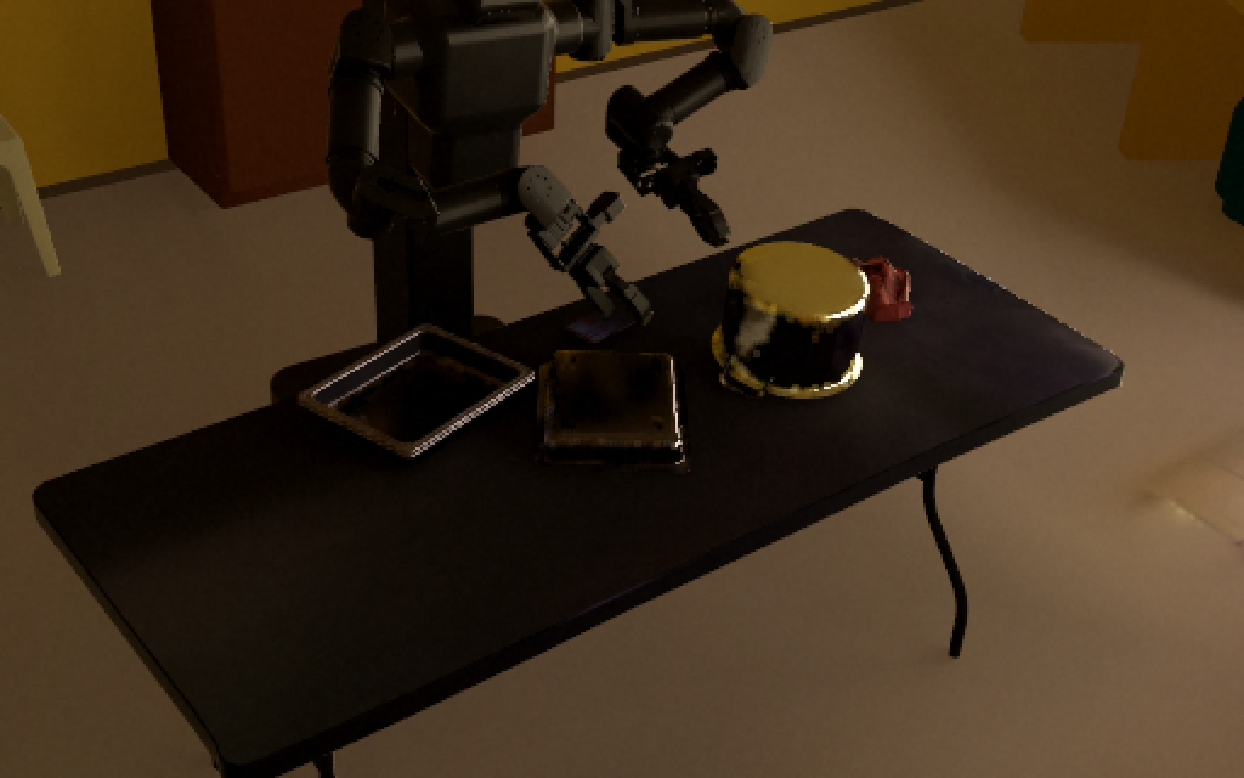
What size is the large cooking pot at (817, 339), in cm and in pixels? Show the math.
Physical size ≈ 29.4 cm
Edge pixels: (782, 398), (798, 243)
Size in pixels = sqrt((798 - 782)^2 + (398 - 243)^2) = 156 px
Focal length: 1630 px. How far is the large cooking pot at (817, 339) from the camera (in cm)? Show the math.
Distance from the camera = focal length * physical size / size in pixels = 1630 * 29.4 / 156 = 307.2 cm
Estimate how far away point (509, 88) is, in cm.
291.6
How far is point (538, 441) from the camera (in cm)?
273.4
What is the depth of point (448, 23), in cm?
279.7
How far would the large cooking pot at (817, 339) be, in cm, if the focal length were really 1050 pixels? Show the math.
Distance from the camera = focal length * physical size / size in pixels = 1050 * 29.4 / 156 = 197.9 cm
